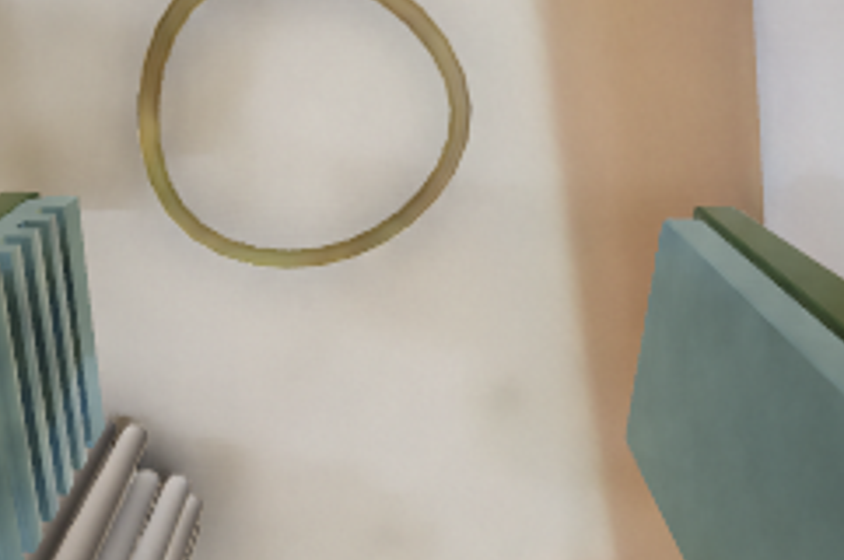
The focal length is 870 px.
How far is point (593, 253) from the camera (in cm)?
12.2
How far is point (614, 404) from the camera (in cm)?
13.3
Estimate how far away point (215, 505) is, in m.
0.145
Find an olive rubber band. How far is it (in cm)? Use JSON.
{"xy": [152, 155], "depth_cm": 11.6}
